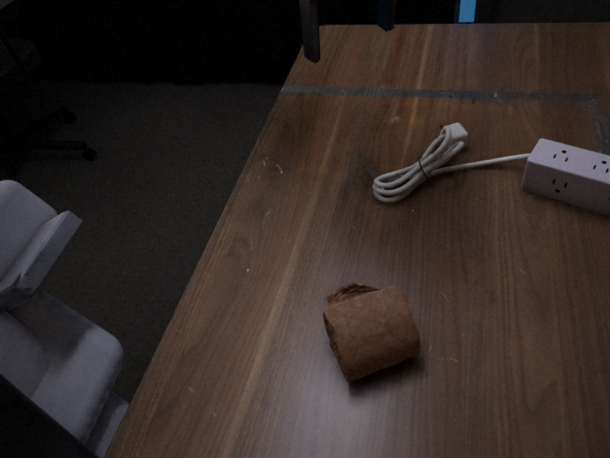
The Euclidean distance from the tan bandage wrap at [380, 343] to the white power strip at [561, 173] measures 12 inches.
The range offset of the white power strip at [561, 173] beyond point [399, 444] is 5 inches.
Checking the tan bandage wrap at [380, 343] against point [62, 318], the farther from the camera turns out to be point [62, 318].
The real-world distance between point [377, 293] and point [293, 2] is approximately 77 inches.
Of point [272, 421] and point [265, 240], the one in front from the camera's view is point [272, 421].
